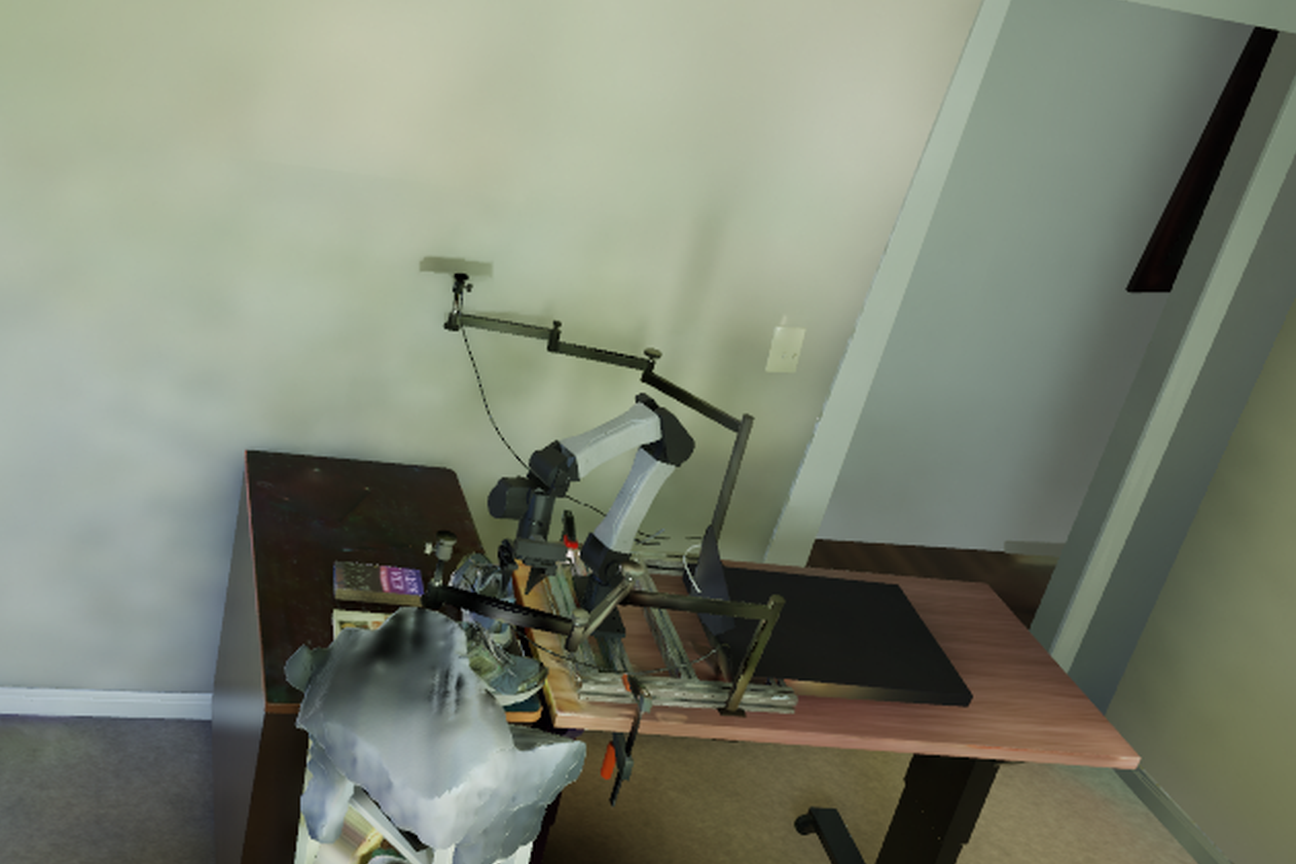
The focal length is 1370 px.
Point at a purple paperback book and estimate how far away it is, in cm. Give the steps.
Pixel: (400, 591)
Edge pixels: (333, 580), (423, 588)
Span in the image = sqrt((423 - 333)**2 + (588 - 580)**2) = 90 px
Physical span ~ 17.3 cm
Distance from the camera = focal length * physical span / span in the image = 1370 * 17.3 / 90 = 263.3 cm
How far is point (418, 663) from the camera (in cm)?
196.8
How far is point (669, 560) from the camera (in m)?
2.901
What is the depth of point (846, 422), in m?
3.349
